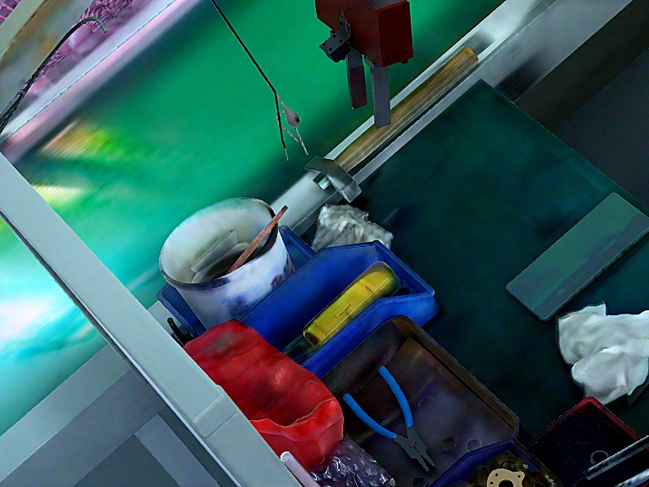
Is it the blue handled pliers at pixel (x=412, y=446) or point (x=26, y=124) that's farther from the camera? -> Point (x=26, y=124).
Please report the distance between the lens and the wooden handled hammer at pixel (x=332, y=169). (Unit: metres) -> 2.86 meters.
Measure how far the wooden handled hammer at pixel (x=332, y=169) and the blue handled pliers at pixel (x=412, y=446) are from each other. (Unit: metres) -> 0.46 meters.
